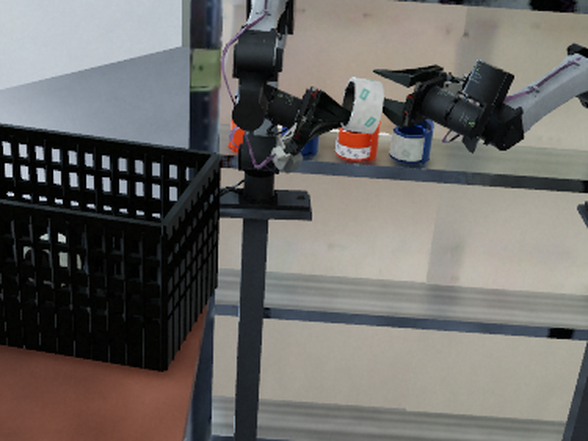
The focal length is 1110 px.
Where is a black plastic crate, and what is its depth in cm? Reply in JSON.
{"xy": [127, 276], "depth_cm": 177.3}
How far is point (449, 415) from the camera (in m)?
3.06
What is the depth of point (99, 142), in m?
1.97
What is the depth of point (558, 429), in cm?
303.7
